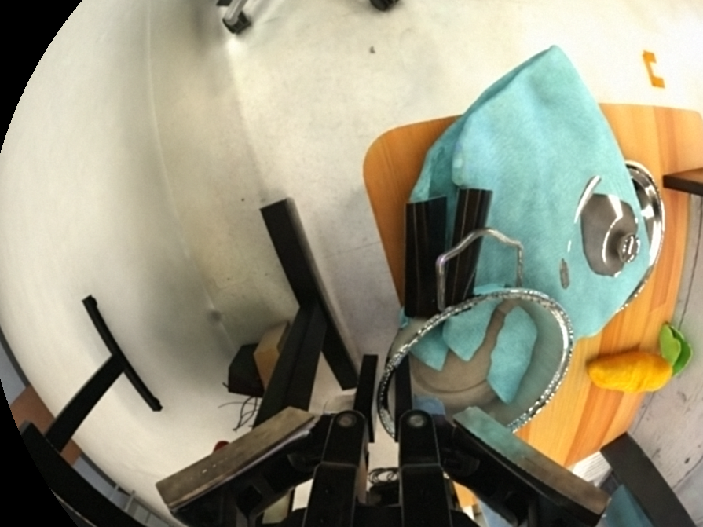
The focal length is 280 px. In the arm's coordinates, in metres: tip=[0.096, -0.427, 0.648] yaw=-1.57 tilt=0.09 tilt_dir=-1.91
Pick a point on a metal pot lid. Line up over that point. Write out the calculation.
Metal pot lid: at (619, 227)
Going straight down, the gripper lands at: (373, 202)
Gap right in the picture ≈ 0.131 m
Gap up in the picture ≈ 0.071 m (as if seen from straight overhead; perspective puts the point's pixel below the landing spot)
Picture right, in the arm's axes = (cos(yaw), sin(yaw)) = (cos(-1.57), sin(-1.57)) = (0.001, -1.000)
Picture up, in the arm's axes = (-sin(yaw), cos(yaw)) = (1.000, 0.001)
Move = gap right × picture right + gap up × picture up = 0.131 × (0.001, -1.000) + 0.071 × (1.000, 0.001) = (0.071, -0.131) m
Target = tip + move = (0.096, -0.427) + (0.071, -0.131) = (0.167, -0.558) m
Distance to move = √(0.071² + (-0.131)²) = 0.149 m
Lined up already (within 0.02 m)? 0.149 ≥ 0.02, so no
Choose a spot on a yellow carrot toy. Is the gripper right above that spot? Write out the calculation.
Yellow carrot toy: at (638, 369)
Going straight down, the gripper lands at: (373, 202)
Gap right in the picture ≈ 0.198 m
Gap up in the picture ≈ -0.037 m
Picture right, in the arm's axes = (cos(yaw), sin(yaw)) = (cos(-1.57), sin(-1.57)) = (0.001, -1.000)
Picture up, in the arm's axes = (-sin(yaw), cos(yaw)) = (1.000, 0.001)
Move = gap right × picture right + gap up × picture up = 0.198 × (0.001, -1.000) + (-0.037) × (1.000, 0.001) = (-0.037, -0.198) m
Target = tip + move = (0.096, -0.427) + (-0.037, -0.198) = (0.059, -0.625) m
Distance to move = √((-0.037)² + (-0.198)²) = 0.201 m
Lined up (within 0.02 m)? 0.201 ≥ 0.02, so no
